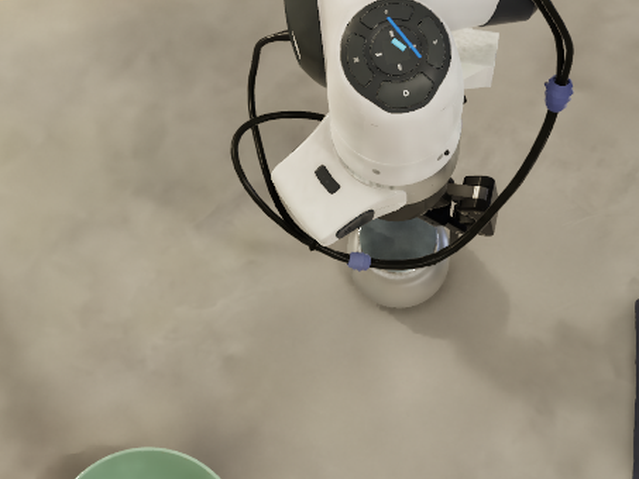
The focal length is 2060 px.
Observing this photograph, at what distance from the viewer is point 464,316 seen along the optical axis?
1.660 metres

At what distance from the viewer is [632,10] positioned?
5.695 ft

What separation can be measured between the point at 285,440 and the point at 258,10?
374mm

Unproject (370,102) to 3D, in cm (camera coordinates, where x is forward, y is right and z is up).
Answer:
(126.9, 3.1, 8.5)

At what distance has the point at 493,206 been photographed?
1.457m

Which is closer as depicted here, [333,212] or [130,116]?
[333,212]

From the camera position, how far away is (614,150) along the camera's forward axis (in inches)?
66.87

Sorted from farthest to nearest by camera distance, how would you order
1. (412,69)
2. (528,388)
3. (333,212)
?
(528,388), (333,212), (412,69)

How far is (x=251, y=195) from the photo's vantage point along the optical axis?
1431 millimetres

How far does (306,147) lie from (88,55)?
15.66 inches

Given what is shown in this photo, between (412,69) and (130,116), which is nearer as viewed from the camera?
(412,69)

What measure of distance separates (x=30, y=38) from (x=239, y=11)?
0.180 m

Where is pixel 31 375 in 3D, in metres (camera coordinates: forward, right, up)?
(1.660, -0.233, -0.110)

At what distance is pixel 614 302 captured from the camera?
165.9 cm

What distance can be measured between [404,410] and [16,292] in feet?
1.091

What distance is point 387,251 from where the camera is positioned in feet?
5.292

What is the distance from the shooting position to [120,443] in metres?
1.640
